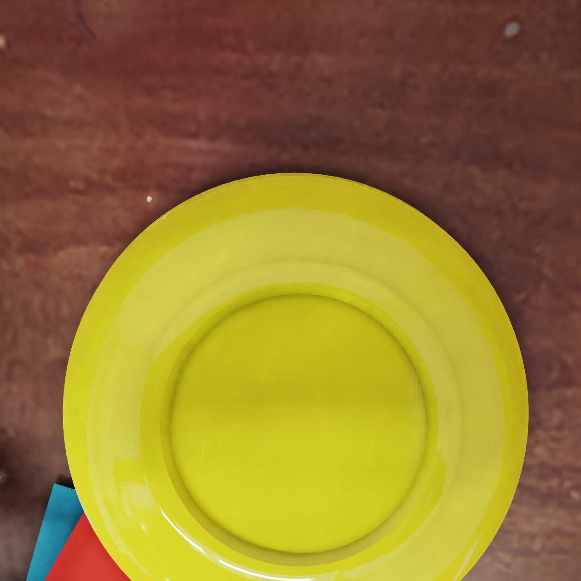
**Question:** I want to know how far the yellow green bowl near (x=332, y=390) is from the camera.
**Answer:** 4.6 inches

**Question:** Give the depth of pixel (x=189, y=525) relative to the camera.
**Answer:** 4.4 inches

**Question:** How far is pixel (x=108, y=576) from me, looking through this camera?
**Answer:** 6.2 inches

**Question:** Please tell me whether pixel (x=484, y=213) or pixel (x=370, y=482) is farther from the camera.
**Answer:** pixel (x=484, y=213)

**Question:** Am I right that pixel (x=468, y=333) is closer to the camera than pixel (x=477, y=110), or not? (Y/N)
**Answer:** Y

**Question:** What's the spatial distance between the yellow green bowl near (x=332, y=390) and pixel (x=477, y=110)?
**Answer:** 3.5 inches

**Question:** Camera distance of pixel (x=145, y=104)?
**Answer:** 6.7 inches

